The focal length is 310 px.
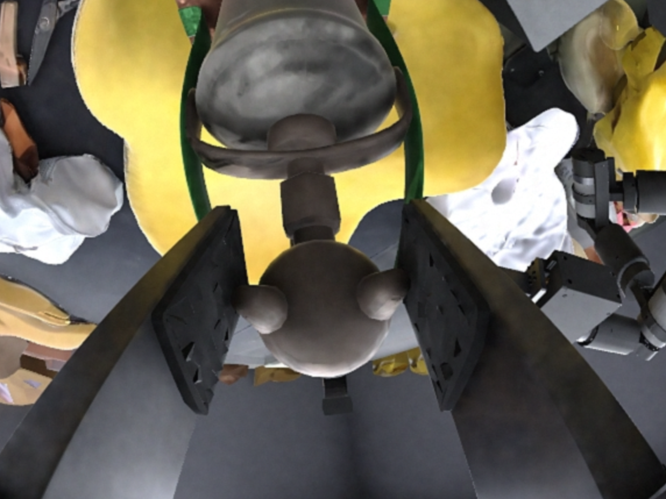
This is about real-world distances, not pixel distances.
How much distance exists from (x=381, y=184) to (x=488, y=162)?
173 millimetres

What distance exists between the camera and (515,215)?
770 mm

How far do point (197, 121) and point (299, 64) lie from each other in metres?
0.068

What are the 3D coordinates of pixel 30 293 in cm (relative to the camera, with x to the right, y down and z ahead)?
(-125.4, 20.2, 84.4)

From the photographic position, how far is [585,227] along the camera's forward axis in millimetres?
433

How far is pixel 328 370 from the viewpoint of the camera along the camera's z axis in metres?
0.074

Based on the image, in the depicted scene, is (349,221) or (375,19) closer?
(375,19)

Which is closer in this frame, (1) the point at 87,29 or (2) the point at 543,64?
(1) the point at 87,29

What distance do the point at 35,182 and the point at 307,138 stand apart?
50.9cm

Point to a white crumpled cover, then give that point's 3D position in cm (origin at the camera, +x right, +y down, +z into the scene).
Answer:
[7,191], at (-50.8, -8.5, 28.5)

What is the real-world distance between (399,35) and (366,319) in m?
0.392

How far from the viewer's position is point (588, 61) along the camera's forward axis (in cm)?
57.3

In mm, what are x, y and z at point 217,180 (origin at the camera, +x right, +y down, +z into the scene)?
(-171, -101, 428)

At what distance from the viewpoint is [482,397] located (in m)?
0.037

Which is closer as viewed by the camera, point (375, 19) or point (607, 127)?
point (375, 19)

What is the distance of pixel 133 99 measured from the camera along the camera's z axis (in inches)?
10.32

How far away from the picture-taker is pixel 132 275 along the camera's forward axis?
0.858 metres

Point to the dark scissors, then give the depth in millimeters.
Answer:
(57,8), 190 millimeters

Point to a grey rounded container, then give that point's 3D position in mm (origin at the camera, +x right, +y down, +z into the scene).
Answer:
(280,102), at (-21, -60, 115)

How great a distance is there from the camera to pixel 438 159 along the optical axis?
0.421 m
